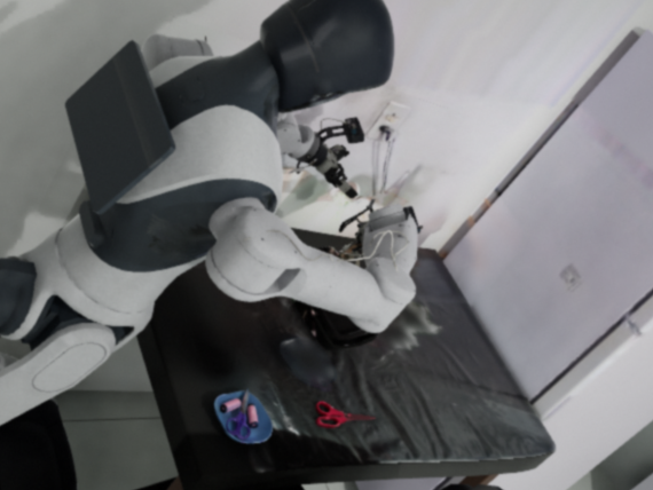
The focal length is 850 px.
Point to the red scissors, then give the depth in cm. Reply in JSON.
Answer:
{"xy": [336, 415], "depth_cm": 192.0}

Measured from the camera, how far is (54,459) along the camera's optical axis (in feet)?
6.894

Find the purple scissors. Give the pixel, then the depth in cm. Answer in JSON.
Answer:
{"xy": [238, 419], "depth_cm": 173.8}

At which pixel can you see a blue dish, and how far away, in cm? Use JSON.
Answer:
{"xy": [257, 435], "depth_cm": 174.9}

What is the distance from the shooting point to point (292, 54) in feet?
4.377

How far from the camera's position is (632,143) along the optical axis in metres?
2.272

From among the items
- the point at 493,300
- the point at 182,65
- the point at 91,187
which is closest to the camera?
the point at 91,187

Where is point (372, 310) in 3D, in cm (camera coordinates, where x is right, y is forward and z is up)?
(8.1, 147.9, -11.4)

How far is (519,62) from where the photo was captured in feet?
7.417

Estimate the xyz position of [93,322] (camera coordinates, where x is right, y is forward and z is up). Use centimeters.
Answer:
(-43.9, 160.9, -14.6)

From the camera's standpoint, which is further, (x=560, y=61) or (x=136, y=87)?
(x=560, y=61)

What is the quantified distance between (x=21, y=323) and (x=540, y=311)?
1.461 m

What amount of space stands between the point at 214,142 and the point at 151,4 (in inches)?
20.64

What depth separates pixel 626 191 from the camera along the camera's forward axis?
2.270 m

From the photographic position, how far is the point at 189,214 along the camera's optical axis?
55.00 inches

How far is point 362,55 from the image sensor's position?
4.458ft

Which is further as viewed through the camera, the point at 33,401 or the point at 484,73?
the point at 484,73

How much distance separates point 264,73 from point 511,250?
1.373 metres

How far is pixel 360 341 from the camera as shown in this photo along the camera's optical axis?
217.7 centimetres

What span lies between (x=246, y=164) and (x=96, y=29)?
22.69 inches
